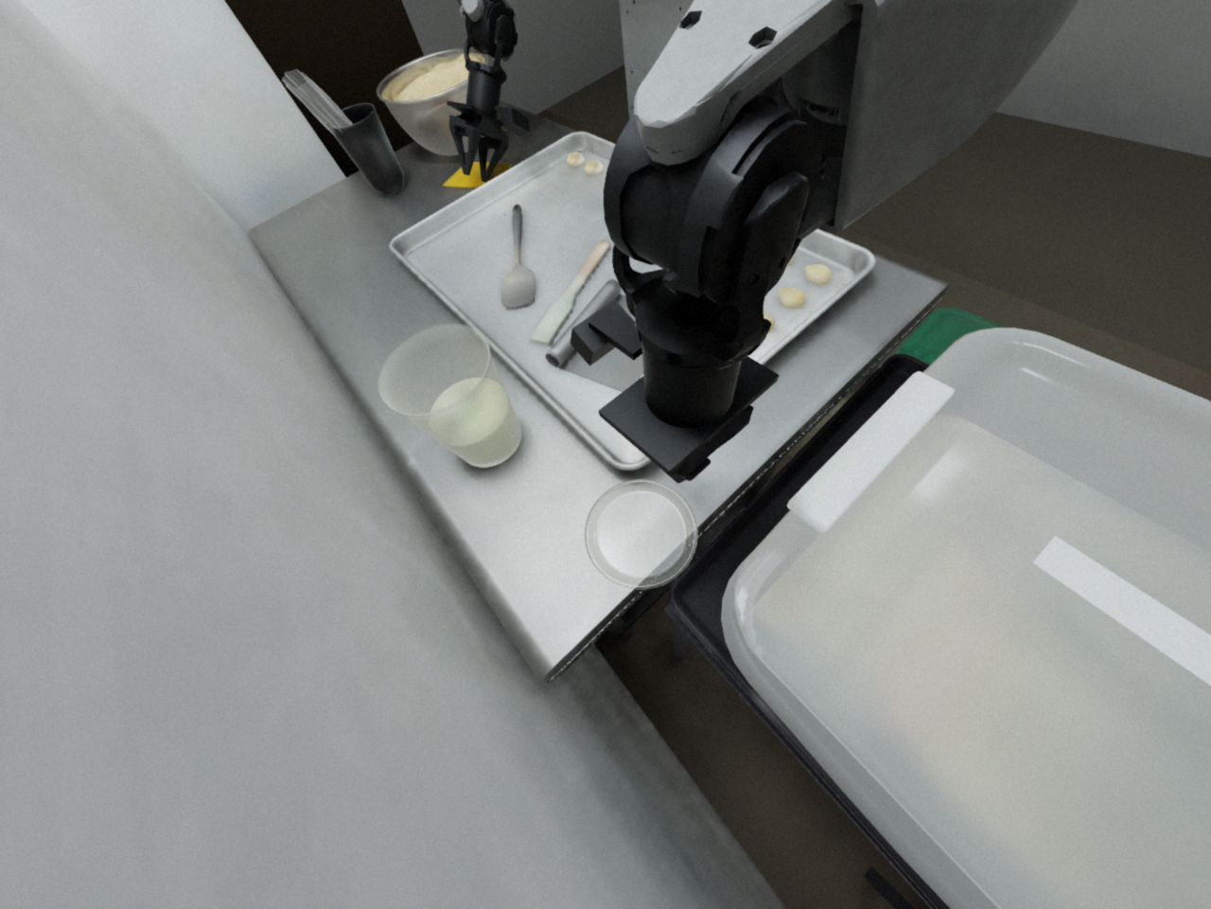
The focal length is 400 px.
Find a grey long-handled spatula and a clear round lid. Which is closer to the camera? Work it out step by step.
Grey long-handled spatula: at (514, 282), depth ≈ 63.6 cm
Clear round lid: at (657, 536), depth ≈ 41.4 cm
Depths: 41.4 < 63.6
Answer: clear round lid
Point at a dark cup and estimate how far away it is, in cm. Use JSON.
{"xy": [384, 171], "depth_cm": 81.3}
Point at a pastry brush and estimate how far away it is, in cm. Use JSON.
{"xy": [545, 325], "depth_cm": 57.6}
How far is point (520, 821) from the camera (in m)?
0.241
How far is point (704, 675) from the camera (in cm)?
107.7
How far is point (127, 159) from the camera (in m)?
0.491
